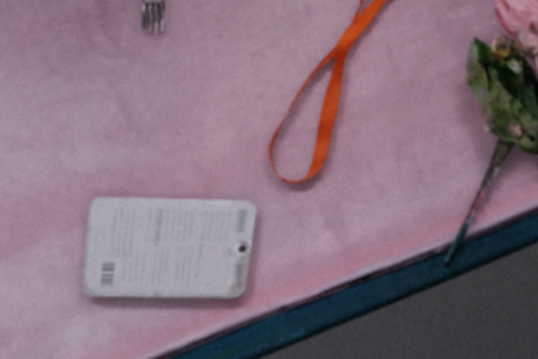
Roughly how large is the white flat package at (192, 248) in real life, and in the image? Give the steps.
Physical span ≈ 17.5 cm
Edges: (86, 246), (250, 250)
Span in the image = √((250 − 86)² + (250 − 246)²) = 164 px
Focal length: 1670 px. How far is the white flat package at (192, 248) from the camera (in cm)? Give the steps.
Depth = focal length × physical span / span in the image = 1670 × 17.5 / 164 = 178.2 cm
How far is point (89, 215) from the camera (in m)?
1.80
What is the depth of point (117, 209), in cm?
179.6
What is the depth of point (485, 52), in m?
1.79
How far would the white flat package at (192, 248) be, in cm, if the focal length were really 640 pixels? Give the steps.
Depth = focal length × physical span / span in the image = 640 × 17.5 / 164 = 68.3 cm
